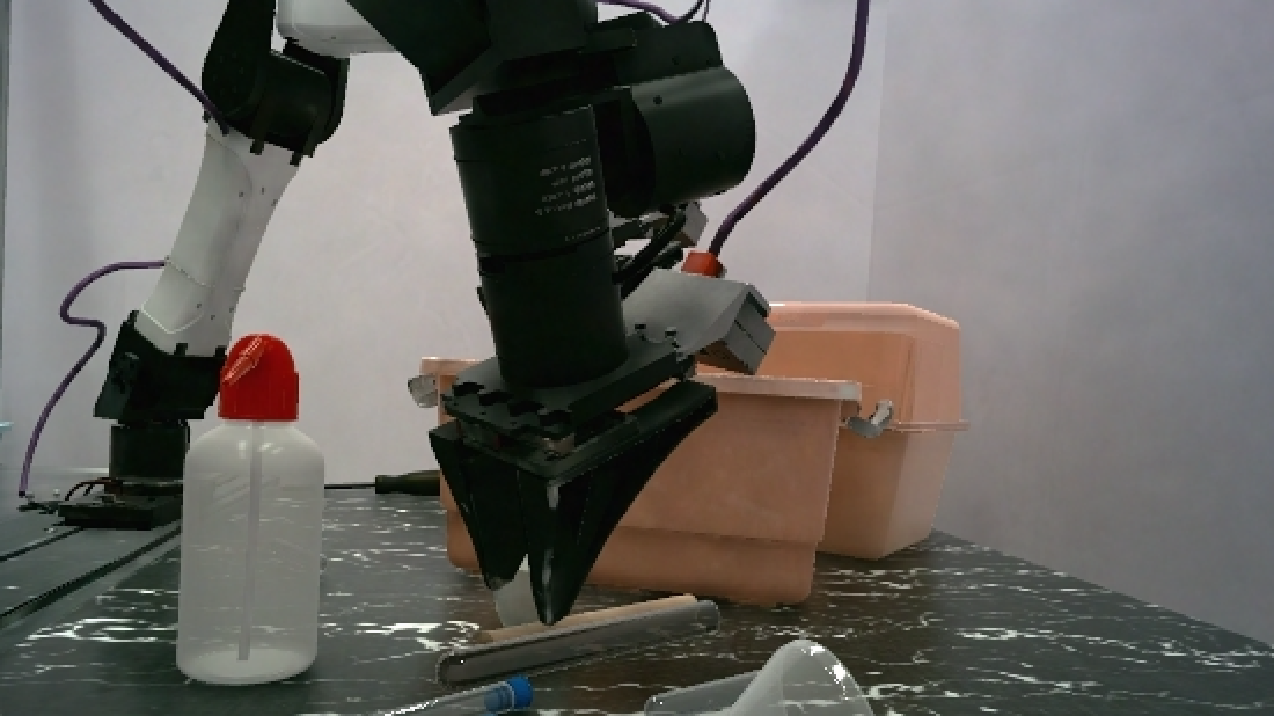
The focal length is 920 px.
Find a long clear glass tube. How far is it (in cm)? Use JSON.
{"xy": [598, 645], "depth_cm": 44.9}
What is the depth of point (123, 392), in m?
0.781
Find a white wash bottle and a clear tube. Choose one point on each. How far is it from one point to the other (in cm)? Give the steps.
White wash bottle: pixel (265, 573), depth ≈ 39.3 cm
Clear tube: pixel (462, 705), depth ≈ 36.1 cm
Difference in the image plane ≈ 10.0 cm
Depth difference = 39.3 - 36.1 = 3.2 cm
Distance = √(difference in the image plane² + depth difference²) = √(10.0² + 3.2²) = 10.5 cm
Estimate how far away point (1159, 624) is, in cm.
61.0
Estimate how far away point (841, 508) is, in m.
0.780
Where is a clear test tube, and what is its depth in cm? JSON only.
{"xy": [726, 693], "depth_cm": 39.6}
